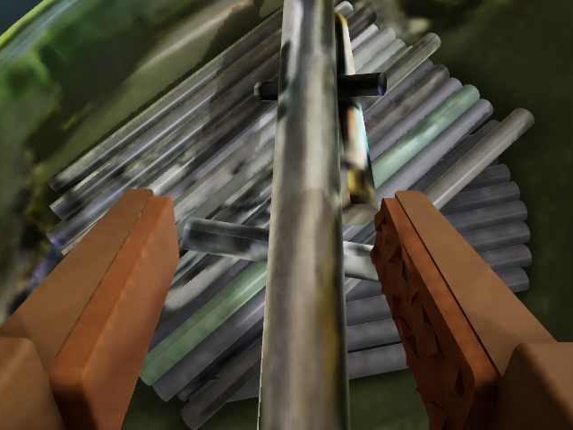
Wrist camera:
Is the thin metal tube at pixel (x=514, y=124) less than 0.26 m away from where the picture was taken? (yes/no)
Yes
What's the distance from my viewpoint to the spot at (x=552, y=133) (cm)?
14 cm
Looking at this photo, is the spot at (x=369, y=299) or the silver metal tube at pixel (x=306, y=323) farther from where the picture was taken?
The spot at (x=369, y=299)
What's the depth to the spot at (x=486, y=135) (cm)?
13 cm
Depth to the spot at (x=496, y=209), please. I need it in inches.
6 in
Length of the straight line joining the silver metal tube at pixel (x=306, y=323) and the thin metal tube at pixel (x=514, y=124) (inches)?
4 in
